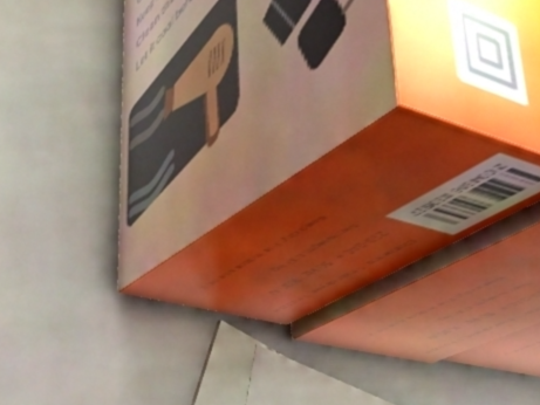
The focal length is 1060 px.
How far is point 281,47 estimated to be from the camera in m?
0.234

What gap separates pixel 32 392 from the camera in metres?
0.254

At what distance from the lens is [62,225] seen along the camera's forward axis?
0.906 feet

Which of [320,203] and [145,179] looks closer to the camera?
[320,203]

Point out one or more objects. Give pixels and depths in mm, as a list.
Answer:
- orange box (321, 82): 218 mm

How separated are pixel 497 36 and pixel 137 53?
11.5 cm

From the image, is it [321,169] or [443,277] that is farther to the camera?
[443,277]

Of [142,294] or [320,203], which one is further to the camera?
[142,294]

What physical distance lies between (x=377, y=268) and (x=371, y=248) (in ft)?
0.044

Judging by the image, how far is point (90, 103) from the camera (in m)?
0.296

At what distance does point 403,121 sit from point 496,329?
12.3 centimetres

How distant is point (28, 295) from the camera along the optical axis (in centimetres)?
26.3

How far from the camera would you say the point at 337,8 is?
21.9cm

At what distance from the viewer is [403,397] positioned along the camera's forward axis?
32.3cm

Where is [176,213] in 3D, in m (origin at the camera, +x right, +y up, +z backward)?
(-0.023, -0.003, -0.258)

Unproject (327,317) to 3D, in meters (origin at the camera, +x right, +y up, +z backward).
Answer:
(0.016, -0.032, -0.293)

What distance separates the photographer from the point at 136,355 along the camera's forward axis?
274 mm

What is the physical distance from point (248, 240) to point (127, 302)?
0.048m
